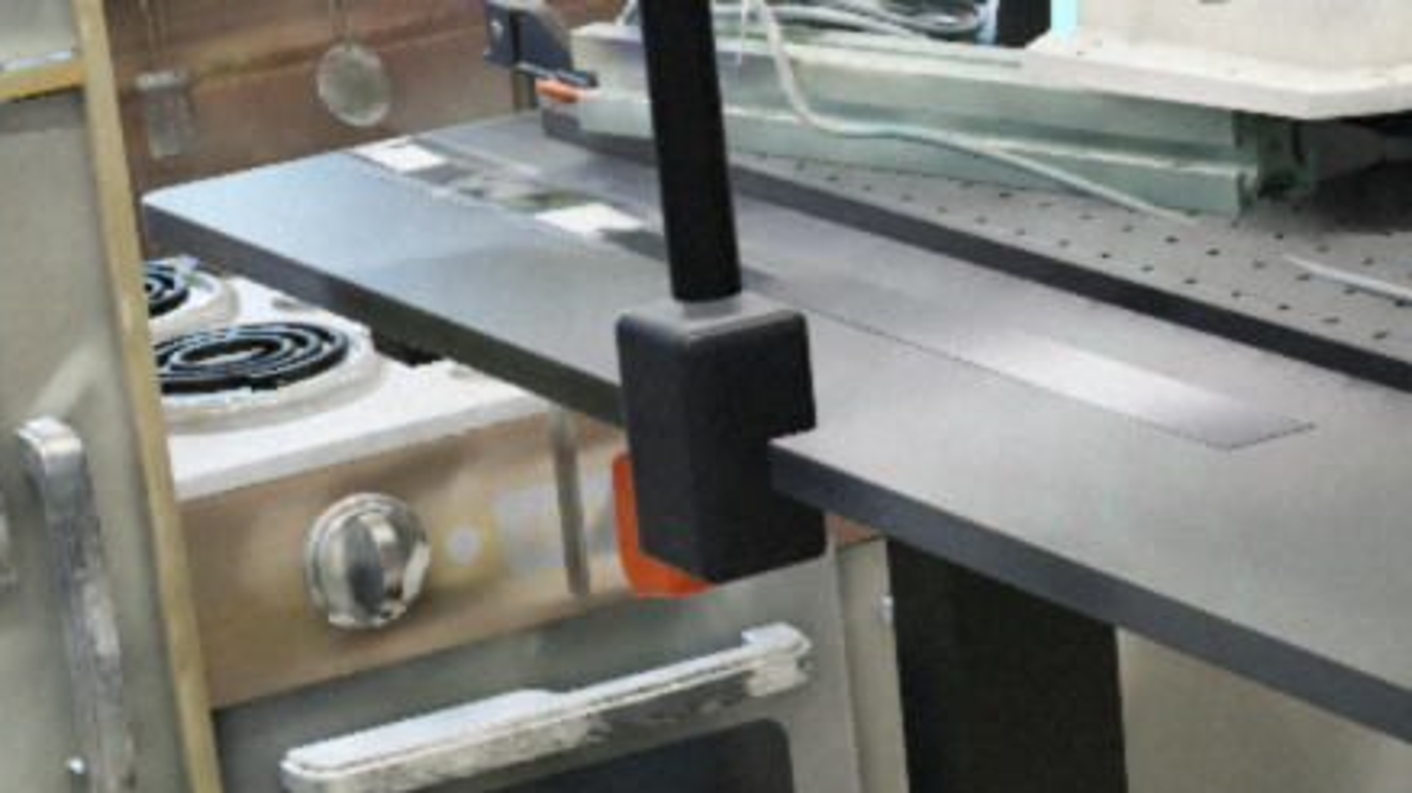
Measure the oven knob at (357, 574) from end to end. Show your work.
True size ≈ 5.1 cm
Endpoints: (327, 605), (412, 520)
Size in pixels = √((412 - 327)² + (605 - 520)²) = 120 px
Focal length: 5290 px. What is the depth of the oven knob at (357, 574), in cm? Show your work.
Depth = focal length · true size / size in pixels = 5290 · 5.1 / 120 = 224.8 cm
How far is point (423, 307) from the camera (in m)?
1.813
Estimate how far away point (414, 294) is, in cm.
183.2
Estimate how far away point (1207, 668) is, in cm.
242.7
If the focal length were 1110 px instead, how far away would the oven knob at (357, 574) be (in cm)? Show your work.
Depth = focal length · true size / size in pixels = 1110 · 5.1 / 120 = 47.2 cm
